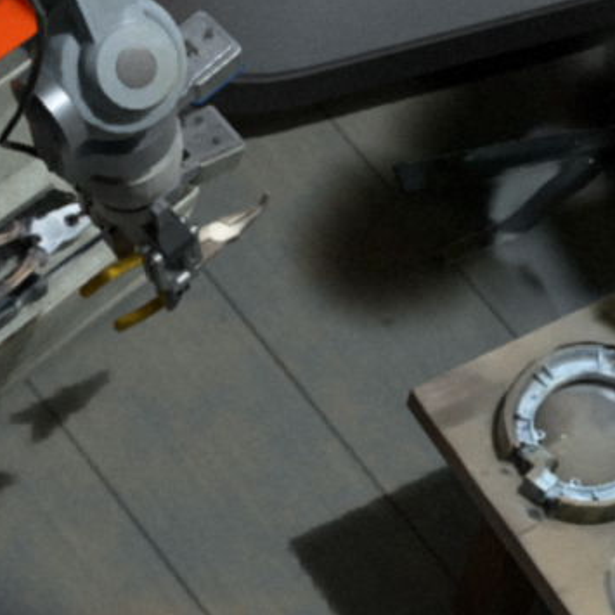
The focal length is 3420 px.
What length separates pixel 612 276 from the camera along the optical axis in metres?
2.813

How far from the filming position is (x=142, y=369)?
8.837 feet

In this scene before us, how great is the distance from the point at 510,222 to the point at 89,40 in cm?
80.1

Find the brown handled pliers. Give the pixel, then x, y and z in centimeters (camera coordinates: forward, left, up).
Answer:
[56, 231], at (270.9, 19.9, 6.0)

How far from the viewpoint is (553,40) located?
9.688 ft

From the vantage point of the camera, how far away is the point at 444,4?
9.107ft

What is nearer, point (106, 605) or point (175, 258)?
point (175, 258)

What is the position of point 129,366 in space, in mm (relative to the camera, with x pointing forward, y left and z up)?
(2694, 140, -46)

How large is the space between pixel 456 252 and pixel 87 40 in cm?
76.2

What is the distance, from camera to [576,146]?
9.410 ft

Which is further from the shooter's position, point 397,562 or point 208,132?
point 397,562

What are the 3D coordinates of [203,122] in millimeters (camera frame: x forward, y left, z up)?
(2293, 70, 124)

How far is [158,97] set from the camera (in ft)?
6.883

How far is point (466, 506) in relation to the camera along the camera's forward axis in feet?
8.729

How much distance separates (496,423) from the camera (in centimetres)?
241.2

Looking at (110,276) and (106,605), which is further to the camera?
(106,605)

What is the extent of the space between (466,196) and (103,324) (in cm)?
33.8

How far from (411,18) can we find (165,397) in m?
0.373
